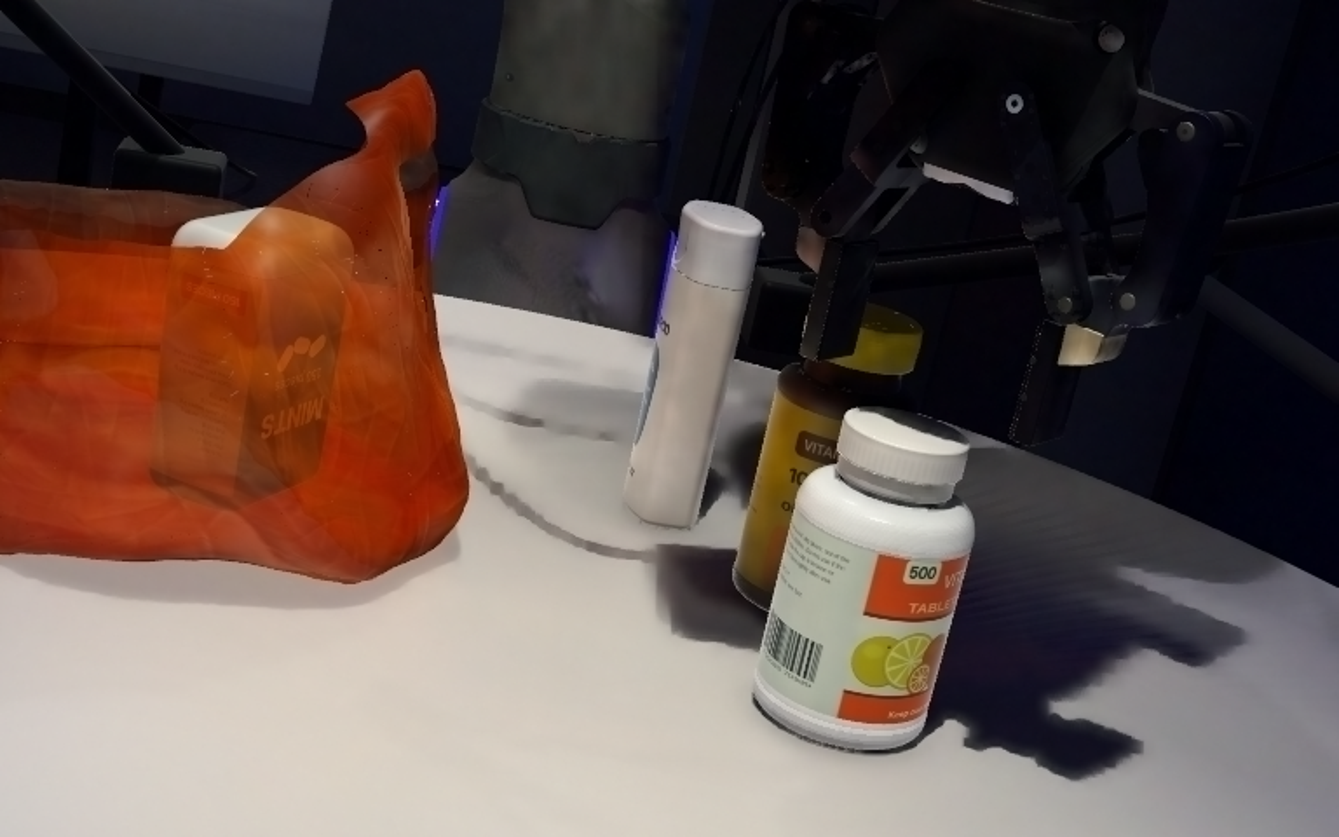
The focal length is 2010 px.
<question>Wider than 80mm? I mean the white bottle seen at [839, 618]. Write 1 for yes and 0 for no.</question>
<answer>0</answer>
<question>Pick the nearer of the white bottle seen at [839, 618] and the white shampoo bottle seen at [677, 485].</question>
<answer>The white bottle, by the look of it.</answer>
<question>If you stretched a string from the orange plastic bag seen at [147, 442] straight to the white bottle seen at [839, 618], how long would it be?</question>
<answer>Straight line: 210mm.</answer>
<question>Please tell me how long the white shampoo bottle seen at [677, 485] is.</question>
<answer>Probably 95mm.</answer>
